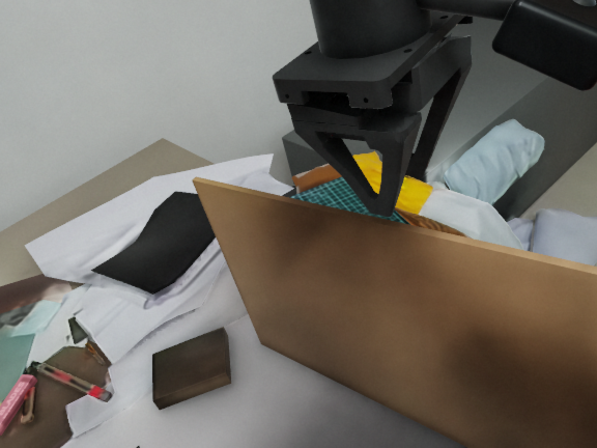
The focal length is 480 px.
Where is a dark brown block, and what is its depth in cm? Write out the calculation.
Pixel: (190, 374)
Edges: (152, 383), (229, 354)
Span in pixels = √((229 - 152)² + (383 - 354)²) = 82 px
Physical span ≈ 9.5 cm
Depth = focal length × physical span / span in pixels = 480 × 9.5 / 82 = 55.6 cm
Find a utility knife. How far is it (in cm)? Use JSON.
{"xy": [104, 397], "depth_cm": 59.0}
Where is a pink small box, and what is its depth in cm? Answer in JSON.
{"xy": [25, 381], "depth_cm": 63.8}
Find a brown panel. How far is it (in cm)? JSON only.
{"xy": [372, 310], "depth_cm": 40.5}
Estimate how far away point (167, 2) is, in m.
1.290
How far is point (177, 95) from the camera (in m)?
1.406
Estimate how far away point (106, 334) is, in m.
0.657
